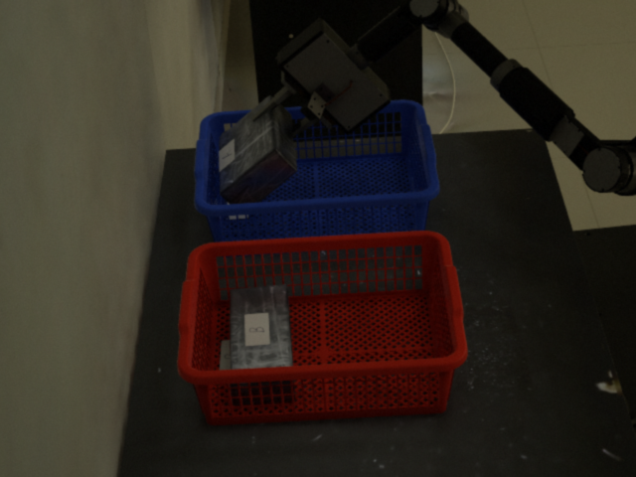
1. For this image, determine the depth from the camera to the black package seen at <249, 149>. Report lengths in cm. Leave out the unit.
188
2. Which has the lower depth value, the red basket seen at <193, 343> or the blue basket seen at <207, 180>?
red basket
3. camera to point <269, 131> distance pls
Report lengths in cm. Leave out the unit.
187
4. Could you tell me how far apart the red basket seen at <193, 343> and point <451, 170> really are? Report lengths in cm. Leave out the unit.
61
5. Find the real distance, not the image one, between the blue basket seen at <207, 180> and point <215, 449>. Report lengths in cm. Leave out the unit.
47
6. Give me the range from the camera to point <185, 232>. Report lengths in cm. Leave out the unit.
194
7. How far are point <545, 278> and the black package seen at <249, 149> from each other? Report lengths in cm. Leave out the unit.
45
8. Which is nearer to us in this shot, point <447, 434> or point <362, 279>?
point <447, 434>
